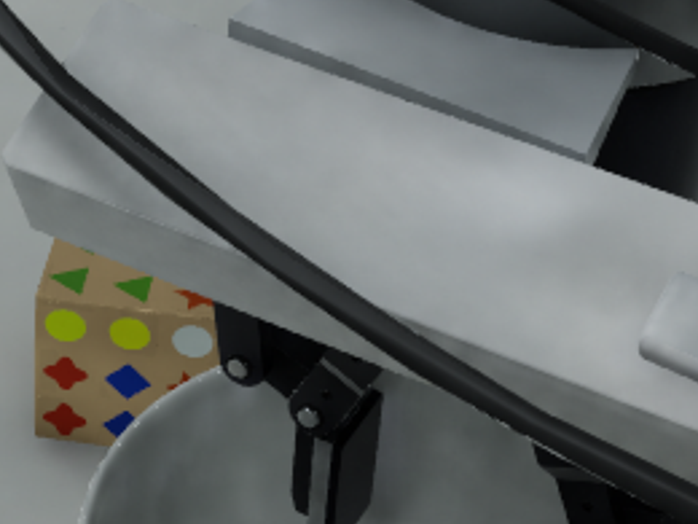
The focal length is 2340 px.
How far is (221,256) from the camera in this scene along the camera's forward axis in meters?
0.382

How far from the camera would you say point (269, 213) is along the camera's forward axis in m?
0.381

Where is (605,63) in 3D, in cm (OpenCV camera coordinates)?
(4.4, -3.4, 39.8)

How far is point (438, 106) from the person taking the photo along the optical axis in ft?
1.277

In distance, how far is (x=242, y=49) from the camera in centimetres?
40.0

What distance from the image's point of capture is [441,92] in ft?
1.277

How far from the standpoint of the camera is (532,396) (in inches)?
14.57

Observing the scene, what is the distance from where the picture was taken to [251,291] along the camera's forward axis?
388 millimetres

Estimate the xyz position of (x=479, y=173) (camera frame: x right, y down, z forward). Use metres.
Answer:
(0.021, -0.014, 0.381)

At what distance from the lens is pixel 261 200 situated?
0.383 metres

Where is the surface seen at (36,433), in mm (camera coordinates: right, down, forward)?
(-91, 50, 682)

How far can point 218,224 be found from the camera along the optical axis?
0.355 meters
